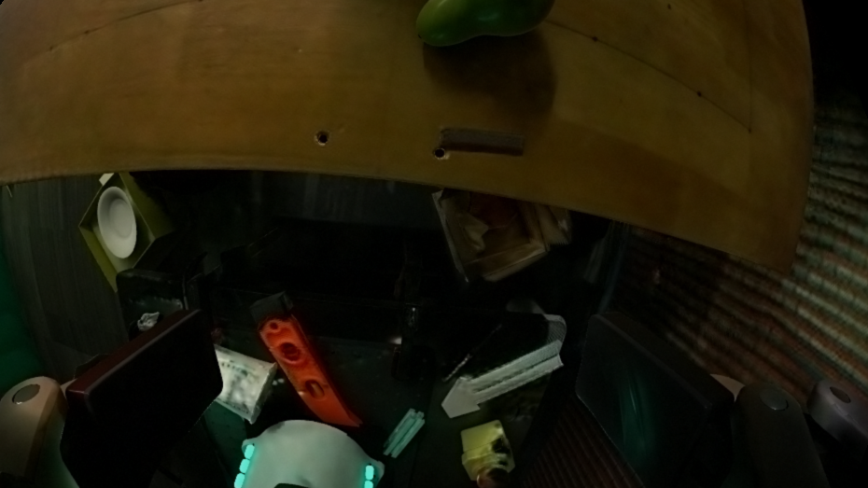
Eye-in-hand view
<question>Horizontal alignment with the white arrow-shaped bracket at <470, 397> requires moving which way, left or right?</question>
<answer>right</answer>
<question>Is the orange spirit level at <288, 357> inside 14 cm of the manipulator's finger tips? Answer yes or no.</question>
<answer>no</answer>
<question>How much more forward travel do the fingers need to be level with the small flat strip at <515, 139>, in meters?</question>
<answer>0.155 m</answer>
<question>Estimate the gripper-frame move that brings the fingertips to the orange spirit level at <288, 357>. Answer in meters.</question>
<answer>left by 0.124 m / down by 0.143 m / forward by 0.231 m</answer>
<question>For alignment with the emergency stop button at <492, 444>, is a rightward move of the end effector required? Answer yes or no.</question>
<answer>yes</answer>
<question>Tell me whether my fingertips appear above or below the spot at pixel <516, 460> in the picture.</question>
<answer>above</answer>
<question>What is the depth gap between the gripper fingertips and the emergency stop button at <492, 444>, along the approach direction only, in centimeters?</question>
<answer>22.9 cm</answer>
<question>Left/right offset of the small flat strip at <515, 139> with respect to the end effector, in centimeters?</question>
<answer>right by 7.8 cm</answer>
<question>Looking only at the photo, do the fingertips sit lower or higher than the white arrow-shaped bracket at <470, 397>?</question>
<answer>higher</answer>
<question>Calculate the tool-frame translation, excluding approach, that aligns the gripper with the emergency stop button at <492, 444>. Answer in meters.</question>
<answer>right by 0.111 m / down by 0.268 m</answer>
